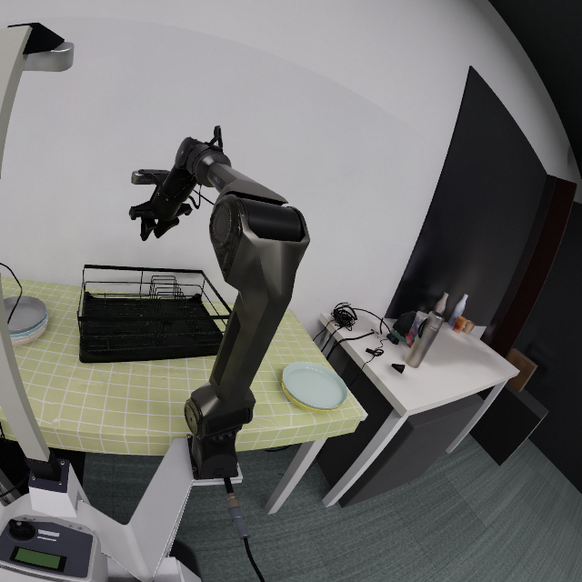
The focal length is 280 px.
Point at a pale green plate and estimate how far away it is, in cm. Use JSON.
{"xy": [307, 384], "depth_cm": 73.8}
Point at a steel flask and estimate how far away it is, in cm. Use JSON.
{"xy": [431, 323], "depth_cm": 95.5}
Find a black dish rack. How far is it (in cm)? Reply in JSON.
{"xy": [92, 319], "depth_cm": 51.0}
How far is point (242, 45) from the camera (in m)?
0.649
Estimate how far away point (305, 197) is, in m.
0.981
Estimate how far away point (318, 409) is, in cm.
64.8
